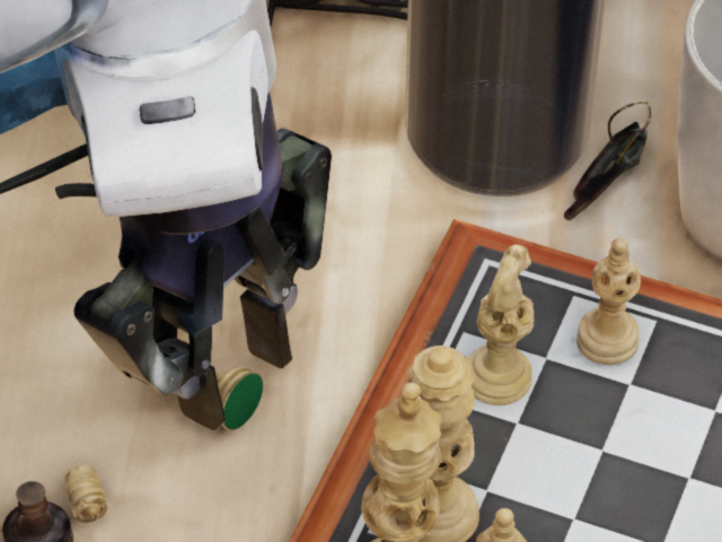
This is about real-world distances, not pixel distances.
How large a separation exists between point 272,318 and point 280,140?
0.264 feet

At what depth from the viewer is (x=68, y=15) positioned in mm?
935

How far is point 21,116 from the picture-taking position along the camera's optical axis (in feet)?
3.45

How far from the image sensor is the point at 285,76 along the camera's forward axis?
131.2 centimetres

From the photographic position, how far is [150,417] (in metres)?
1.17

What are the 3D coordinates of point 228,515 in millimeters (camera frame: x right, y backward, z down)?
(-58, -1129, 107)

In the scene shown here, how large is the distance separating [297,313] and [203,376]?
10.0cm

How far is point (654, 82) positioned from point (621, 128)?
0.04 m

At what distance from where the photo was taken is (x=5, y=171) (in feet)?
4.15

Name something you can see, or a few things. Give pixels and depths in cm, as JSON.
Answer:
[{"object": "dark tapered accessory", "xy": [632, 150], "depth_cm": 126.5}, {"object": "light wooden chessman", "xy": [604, 324], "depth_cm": 115.2}, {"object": "light wooden king", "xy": [397, 517], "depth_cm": 104.1}]

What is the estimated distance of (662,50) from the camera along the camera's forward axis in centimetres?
132.6

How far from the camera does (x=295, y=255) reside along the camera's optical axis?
3.746 feet

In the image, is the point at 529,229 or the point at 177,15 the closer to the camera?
the point at 177,15

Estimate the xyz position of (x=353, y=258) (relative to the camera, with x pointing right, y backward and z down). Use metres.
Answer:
(-0.004, -1.230, -0.006)

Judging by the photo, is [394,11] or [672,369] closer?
[672,369]

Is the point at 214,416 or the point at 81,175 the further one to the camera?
the point at 81,175

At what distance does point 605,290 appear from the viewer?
1.13 meters

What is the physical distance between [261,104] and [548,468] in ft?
0.74
